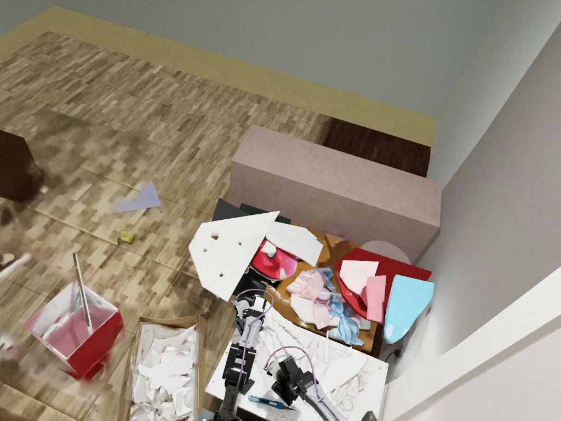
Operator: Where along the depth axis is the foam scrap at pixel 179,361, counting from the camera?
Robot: About 1.99 m.
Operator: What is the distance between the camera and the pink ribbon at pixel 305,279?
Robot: It's roughly 2.05 m from the lens.
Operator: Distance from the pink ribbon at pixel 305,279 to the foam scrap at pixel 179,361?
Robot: Best guess: 0.76 m.
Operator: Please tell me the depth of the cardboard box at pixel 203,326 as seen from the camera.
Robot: Roughly 2.20 m from the viewpoint.
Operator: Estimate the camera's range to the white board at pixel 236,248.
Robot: About 1.99 m from the camera.
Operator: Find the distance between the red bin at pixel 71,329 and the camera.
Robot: The depth is 2.20 m.
